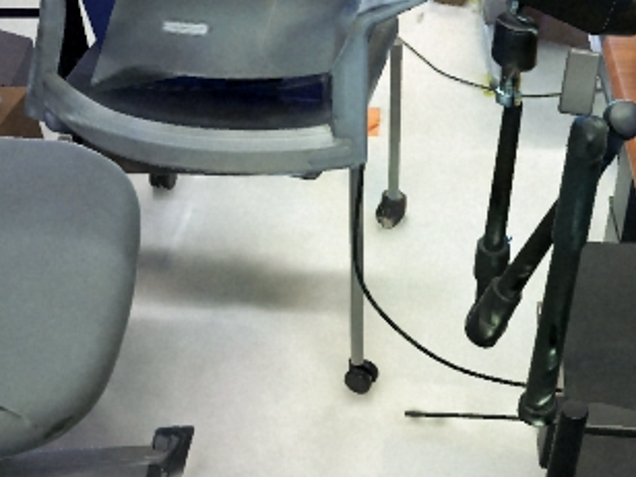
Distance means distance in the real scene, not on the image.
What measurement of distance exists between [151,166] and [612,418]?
1021 millimetres

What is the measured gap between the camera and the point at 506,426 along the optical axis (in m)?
1.731

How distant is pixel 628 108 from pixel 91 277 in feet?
2.675

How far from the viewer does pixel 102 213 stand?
1330 mm

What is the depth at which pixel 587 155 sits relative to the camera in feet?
1.836

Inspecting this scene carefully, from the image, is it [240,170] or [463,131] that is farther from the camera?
[463,131]

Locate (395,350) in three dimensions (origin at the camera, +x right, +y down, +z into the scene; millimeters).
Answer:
(140, 201, 1876)

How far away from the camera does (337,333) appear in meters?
1.913

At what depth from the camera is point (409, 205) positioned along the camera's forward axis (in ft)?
7.241

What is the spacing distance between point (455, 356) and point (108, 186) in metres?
0.767

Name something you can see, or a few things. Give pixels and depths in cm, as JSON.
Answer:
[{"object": "chair", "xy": [195, 3], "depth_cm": 134.5}]

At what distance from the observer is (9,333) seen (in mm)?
1164

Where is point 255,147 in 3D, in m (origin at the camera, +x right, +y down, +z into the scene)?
(-0.091, -0.131, 1.493)

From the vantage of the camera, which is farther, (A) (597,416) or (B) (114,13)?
(B) (114,13)

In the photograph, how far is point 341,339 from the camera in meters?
1.900

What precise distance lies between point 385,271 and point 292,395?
0.364 metres

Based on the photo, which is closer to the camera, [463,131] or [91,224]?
[91,224]

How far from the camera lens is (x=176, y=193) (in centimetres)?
226.3
